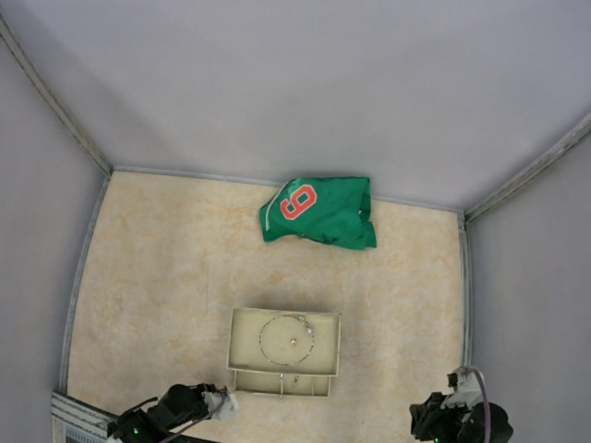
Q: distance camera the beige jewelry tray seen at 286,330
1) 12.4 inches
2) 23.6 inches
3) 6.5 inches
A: 2
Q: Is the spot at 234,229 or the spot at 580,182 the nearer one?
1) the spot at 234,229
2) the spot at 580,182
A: 2
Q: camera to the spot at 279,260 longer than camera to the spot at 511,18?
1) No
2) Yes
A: 2
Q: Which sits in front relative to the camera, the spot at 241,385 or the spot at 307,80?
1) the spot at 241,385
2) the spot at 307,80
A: 2
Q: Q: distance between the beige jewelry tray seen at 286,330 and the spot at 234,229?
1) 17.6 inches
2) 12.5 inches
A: 2
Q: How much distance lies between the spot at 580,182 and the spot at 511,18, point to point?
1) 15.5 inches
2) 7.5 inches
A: 1
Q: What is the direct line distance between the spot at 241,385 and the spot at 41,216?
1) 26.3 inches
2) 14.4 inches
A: 1
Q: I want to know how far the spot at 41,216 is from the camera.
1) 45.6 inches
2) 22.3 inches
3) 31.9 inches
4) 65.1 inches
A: 2
